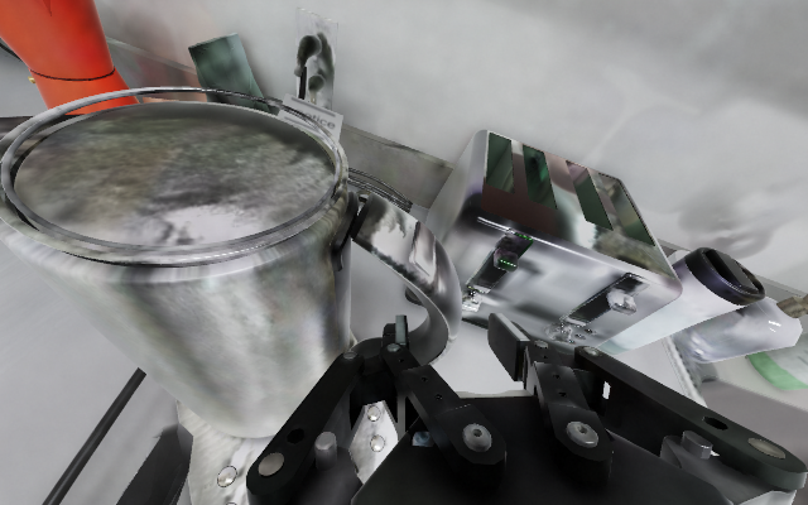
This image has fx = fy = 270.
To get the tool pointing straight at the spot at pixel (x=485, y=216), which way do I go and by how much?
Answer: 0.055 meters right, 0.063 meters up
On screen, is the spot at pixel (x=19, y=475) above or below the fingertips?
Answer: below
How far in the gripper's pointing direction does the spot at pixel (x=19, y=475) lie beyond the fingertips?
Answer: 0.026 meters
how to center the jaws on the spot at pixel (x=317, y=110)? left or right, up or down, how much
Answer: 0.126 meters left, 0.190 meters up
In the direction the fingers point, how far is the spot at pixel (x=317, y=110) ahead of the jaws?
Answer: 0.208 meters
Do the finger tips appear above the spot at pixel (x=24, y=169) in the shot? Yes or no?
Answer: no
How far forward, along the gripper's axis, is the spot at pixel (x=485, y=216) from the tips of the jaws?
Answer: 0.098 meters
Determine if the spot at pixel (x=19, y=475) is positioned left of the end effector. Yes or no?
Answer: yes
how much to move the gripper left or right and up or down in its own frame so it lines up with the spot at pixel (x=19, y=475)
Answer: 0.318 meters left, 0.128 meters down
